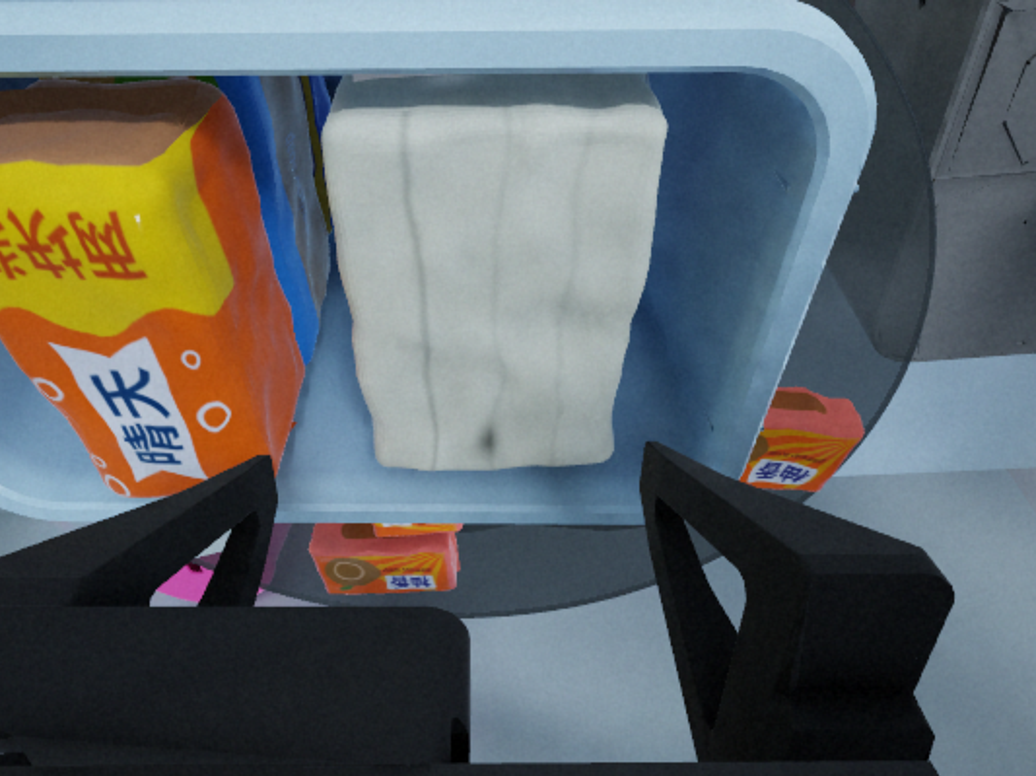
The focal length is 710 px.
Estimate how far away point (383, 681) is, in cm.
8.1
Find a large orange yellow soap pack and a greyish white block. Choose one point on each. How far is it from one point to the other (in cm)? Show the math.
Large orange yellow soap pack: at (152, 222), depth: about 16.9 cm
Greyish white block: at (541, 261), depth: about 19.4 cm
Gap in the image plane: about 9.5 cm
Depth gap = 19.4 - 16.9 = 2.5 cm
Distance = sqrt(gap in the image plane^2 + depth gap^2) = sqrt(9.5^2 + 2.5^2) = 9.8 cm
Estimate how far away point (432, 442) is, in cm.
24.6
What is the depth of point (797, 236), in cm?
18.3
